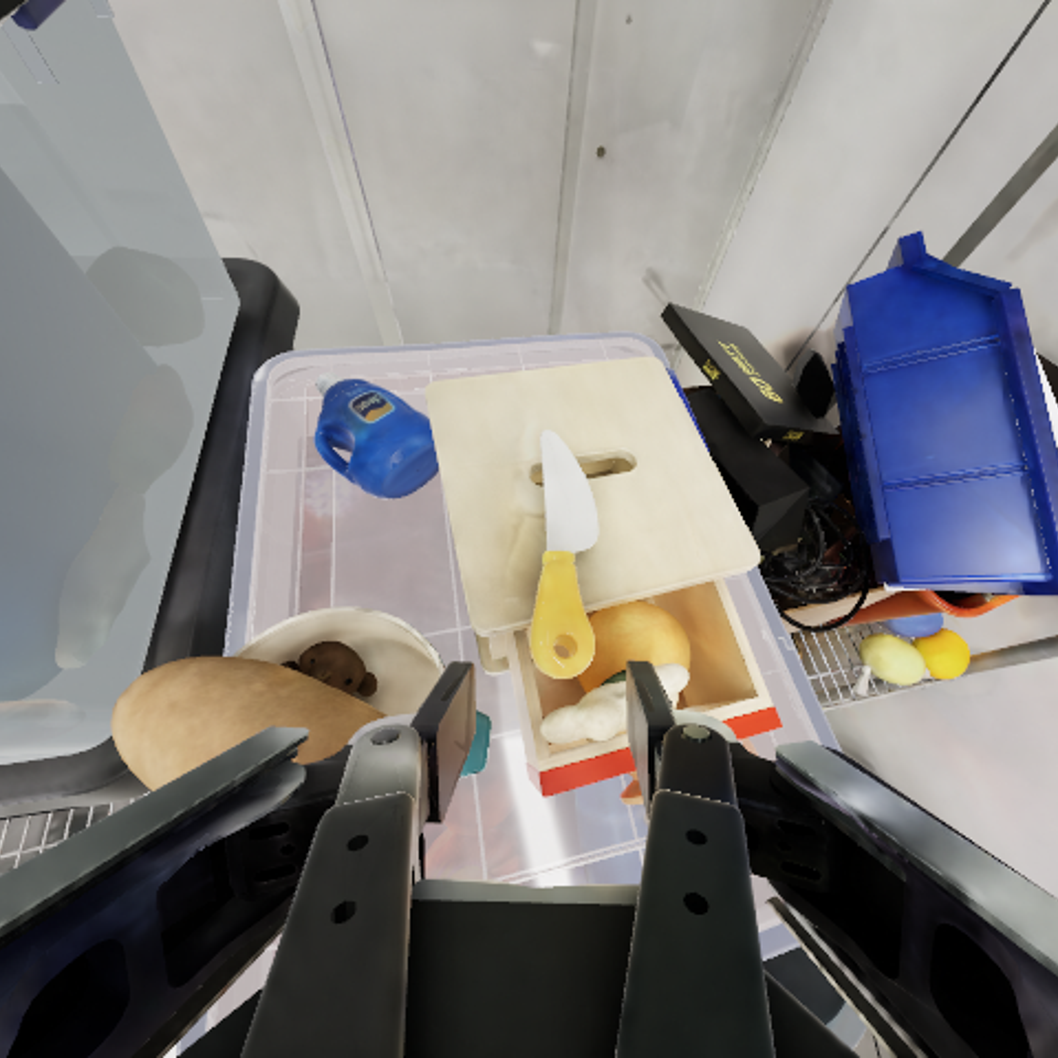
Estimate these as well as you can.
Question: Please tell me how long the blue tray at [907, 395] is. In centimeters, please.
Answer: Approximately 36.9 cm.

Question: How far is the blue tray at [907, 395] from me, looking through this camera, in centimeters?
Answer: It's roughly 44.1 cm from the lens.

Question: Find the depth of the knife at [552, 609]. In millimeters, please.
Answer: I'd estimate 184 mm.

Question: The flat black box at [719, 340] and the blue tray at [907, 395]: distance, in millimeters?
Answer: Around 240 mm.

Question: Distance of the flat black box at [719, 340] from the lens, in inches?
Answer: About 23.6 in from the camera.

